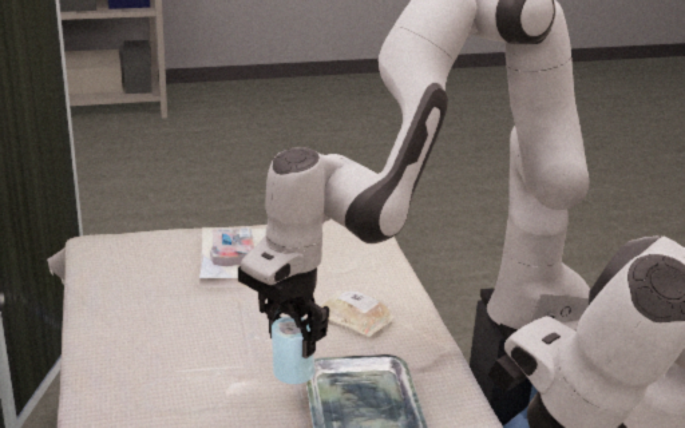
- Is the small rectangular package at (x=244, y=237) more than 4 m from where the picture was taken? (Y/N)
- N
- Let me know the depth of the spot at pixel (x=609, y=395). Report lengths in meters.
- 0.85 m
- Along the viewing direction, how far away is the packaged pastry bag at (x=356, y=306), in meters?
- 1.79 m
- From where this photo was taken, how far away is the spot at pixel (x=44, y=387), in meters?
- 2.66 m
